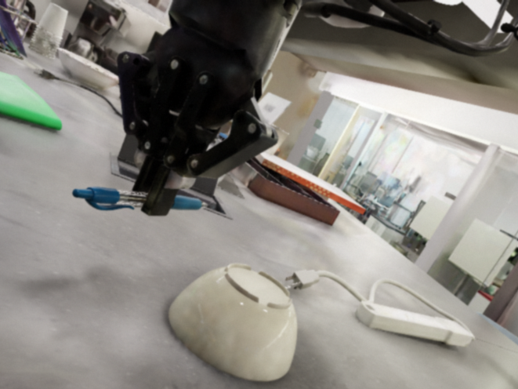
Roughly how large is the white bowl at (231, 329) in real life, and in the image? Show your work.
Real size: about 11.9 cm
Opposite edges: (179, 294), (296, 344)
Size in the image = sqrt((296 - 179)^2 + (344 - 294)^2) = 127 px
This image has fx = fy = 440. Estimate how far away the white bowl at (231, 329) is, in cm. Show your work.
Distance = focal length * real size / size in the image = 440 * 11.9 / 127 = 41.2 cm
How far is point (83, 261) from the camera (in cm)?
42.3
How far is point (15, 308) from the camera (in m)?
0.317
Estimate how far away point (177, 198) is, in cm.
34.4
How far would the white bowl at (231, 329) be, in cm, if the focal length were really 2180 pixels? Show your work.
Distance = focal length * real size / size in the image = 2180 * 11.9 / 127 = 204.3 cm
